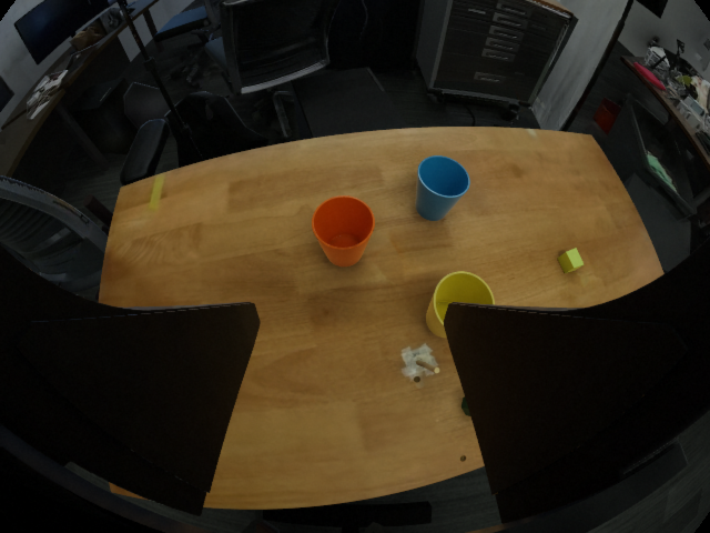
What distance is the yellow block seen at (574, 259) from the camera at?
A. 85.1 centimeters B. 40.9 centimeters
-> B
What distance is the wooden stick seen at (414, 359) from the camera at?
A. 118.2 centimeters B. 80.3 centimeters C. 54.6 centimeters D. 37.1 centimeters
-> D
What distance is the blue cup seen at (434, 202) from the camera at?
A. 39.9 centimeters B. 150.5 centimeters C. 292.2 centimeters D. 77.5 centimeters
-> A
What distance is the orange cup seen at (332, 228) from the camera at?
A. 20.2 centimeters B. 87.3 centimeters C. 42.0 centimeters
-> C
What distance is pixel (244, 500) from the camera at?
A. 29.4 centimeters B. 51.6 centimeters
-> A
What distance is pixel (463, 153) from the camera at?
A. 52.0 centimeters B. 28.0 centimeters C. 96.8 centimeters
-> A
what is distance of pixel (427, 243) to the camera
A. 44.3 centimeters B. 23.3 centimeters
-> A
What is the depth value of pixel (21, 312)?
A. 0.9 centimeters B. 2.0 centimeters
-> B
